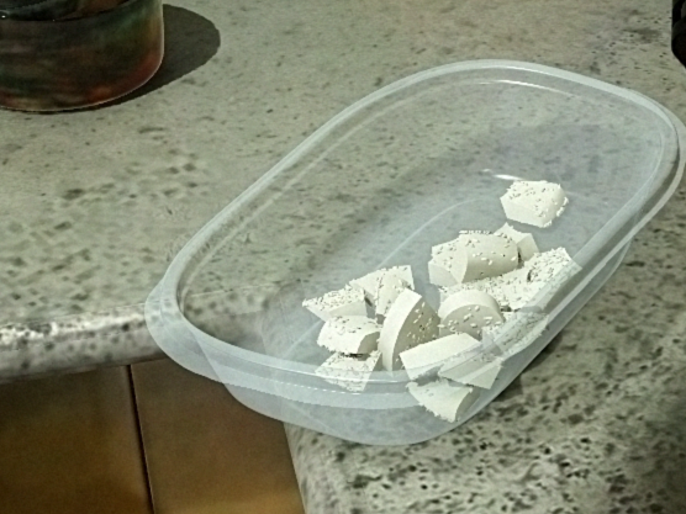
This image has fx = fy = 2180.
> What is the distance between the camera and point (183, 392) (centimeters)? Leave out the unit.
98.4
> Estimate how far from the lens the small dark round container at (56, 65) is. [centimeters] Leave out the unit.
106.5
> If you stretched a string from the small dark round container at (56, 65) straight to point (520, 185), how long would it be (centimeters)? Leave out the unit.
24.7
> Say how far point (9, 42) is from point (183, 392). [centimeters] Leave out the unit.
20.4
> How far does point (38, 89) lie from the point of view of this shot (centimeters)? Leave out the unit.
107.3
